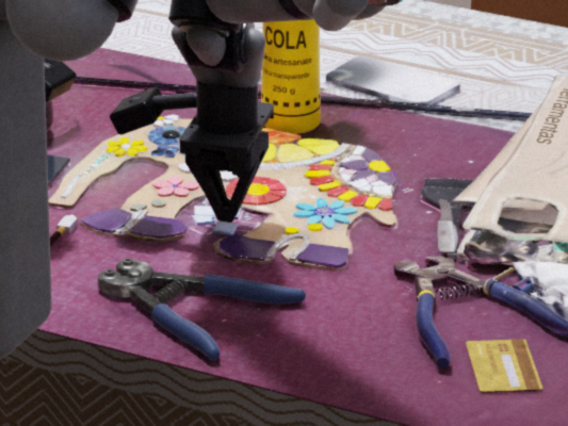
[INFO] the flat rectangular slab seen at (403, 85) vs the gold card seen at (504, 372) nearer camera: the gold card
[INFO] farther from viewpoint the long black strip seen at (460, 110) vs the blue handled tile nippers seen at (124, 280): the long black strip
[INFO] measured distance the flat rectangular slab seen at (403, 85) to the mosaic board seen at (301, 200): 0.3 m
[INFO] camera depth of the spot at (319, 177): 2.5 m
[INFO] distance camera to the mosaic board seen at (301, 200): 2.5 m
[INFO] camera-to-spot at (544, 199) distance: 2.4 m
